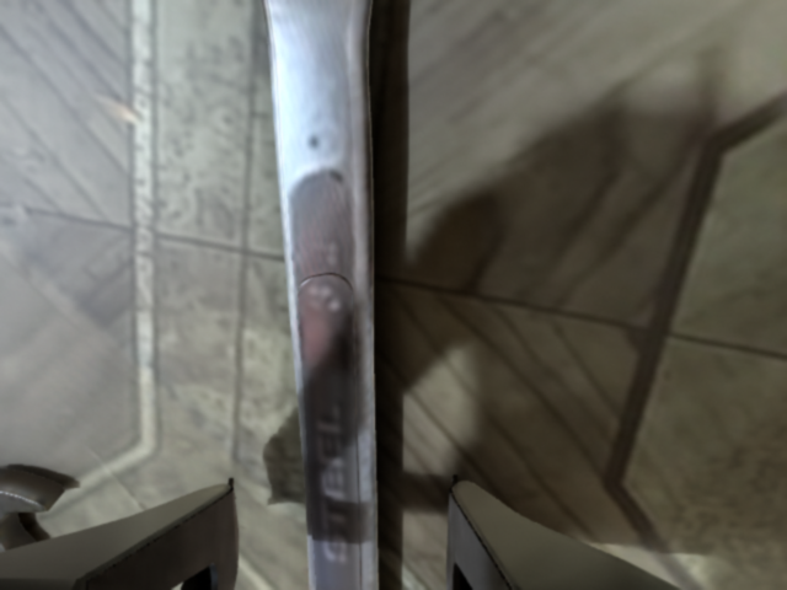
From the wrist camera view, how far is the point at (54, 487) from the fingertips?
A: 5.2 inches
B: 2.5 inches
B
Determine the axial distance between the fingertips and the point at (4, 536).
0.7 inches
Check whether the end effector's approach axis comes within 1.2 inches of the point at (4, 536).
A: No
B: Yes
A
